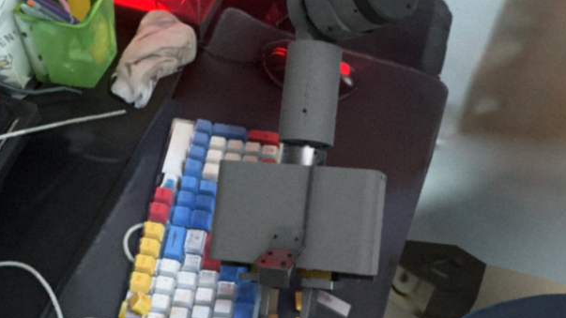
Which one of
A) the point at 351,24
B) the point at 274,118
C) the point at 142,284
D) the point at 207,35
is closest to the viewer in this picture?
the point at 351,24

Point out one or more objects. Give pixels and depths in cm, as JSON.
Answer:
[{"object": "pale pink cloth", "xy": [161, 30], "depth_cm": 85.5}, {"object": "green square container", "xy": [48, 55], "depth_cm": 81.4}]

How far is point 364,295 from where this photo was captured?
0.693 meters

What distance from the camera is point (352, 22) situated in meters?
0.573

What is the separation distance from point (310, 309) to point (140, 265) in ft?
0.563

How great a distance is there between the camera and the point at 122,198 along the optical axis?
2.466 ft

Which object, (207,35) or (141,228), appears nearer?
(141,228)

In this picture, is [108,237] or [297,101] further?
[108,237]

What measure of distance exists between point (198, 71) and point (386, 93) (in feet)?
0.736

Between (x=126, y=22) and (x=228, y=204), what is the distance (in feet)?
1.333

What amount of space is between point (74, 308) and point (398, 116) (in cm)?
41.0

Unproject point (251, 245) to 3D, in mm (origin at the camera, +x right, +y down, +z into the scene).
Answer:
(-26, 70, 590)

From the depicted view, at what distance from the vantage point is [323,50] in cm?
60.1

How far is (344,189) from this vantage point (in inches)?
22.58

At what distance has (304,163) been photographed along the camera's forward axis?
593mm

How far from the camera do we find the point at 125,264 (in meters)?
0.703

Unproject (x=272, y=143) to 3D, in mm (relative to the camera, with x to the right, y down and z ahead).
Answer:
(-11, -16, 778)

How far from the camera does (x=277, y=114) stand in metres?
0.835
